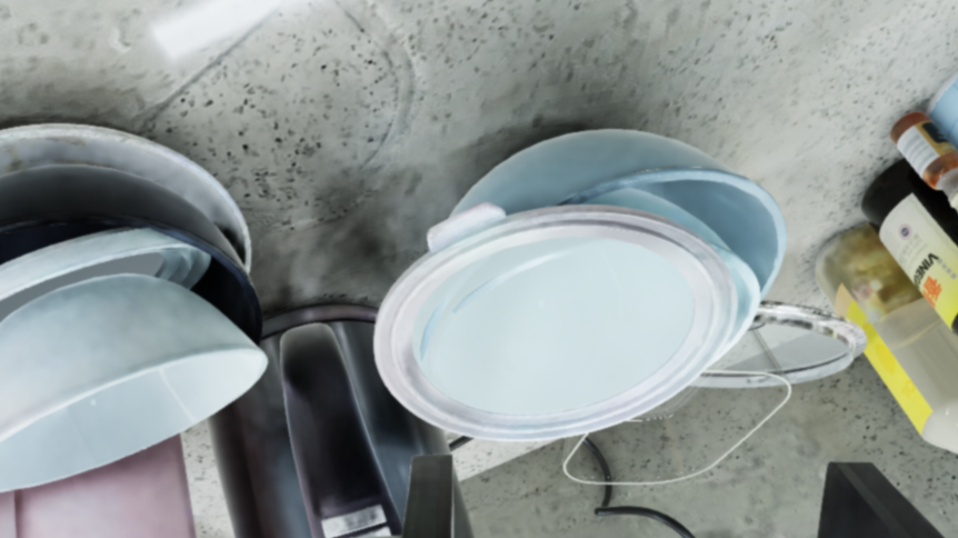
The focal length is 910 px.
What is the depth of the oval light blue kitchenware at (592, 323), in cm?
48.4
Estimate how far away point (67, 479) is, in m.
0.500
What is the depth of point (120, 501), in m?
0.510
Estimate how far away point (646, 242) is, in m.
0.431
